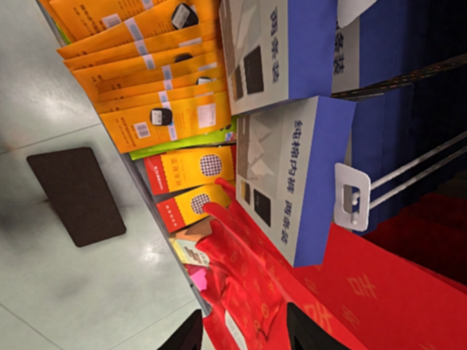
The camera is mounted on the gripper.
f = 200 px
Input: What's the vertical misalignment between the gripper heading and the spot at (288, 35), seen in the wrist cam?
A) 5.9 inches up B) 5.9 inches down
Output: A)
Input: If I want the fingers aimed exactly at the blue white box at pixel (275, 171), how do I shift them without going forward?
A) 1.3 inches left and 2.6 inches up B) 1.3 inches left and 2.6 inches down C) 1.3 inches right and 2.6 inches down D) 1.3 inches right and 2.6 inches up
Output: D)
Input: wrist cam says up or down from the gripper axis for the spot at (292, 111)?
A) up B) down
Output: A)
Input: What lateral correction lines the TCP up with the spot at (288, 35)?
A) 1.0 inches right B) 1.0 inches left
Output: A)
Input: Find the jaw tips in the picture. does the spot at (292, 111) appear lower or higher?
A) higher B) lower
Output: A)
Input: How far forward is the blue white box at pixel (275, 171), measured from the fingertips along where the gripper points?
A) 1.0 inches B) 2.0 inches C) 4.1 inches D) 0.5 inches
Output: C)
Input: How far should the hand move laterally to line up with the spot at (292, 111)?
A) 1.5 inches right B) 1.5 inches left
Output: A)
